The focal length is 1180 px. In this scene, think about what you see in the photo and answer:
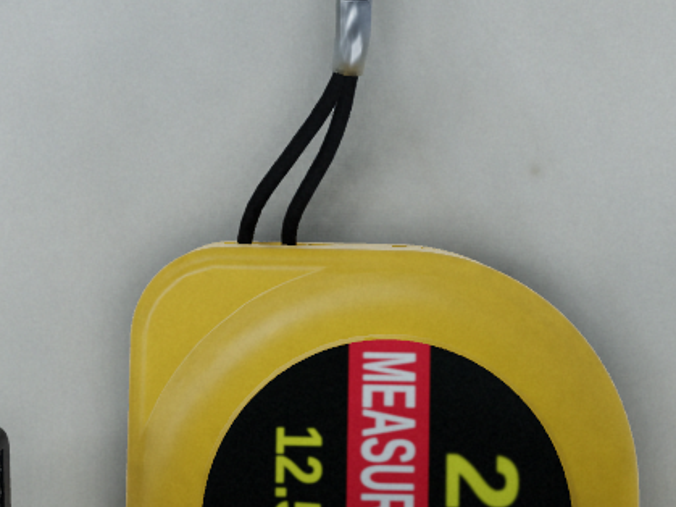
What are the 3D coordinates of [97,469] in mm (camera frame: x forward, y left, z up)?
(152, 30, -27)

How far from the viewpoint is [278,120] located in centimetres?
15.0

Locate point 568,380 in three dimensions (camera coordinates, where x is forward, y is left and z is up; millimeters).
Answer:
(130, -25, -13)

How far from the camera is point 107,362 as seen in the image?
15.1 cm

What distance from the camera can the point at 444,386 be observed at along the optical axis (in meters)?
0.130

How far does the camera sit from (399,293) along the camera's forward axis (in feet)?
0.424

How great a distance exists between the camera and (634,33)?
0.493 ft

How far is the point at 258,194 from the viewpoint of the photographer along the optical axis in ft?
0.444

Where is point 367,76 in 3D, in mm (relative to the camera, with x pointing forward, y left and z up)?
(150, -4, 23)

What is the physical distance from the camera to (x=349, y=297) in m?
0.129

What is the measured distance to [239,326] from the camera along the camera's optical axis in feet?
0.425

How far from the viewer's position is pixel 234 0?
0.490ft

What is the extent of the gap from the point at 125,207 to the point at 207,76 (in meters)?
0.020
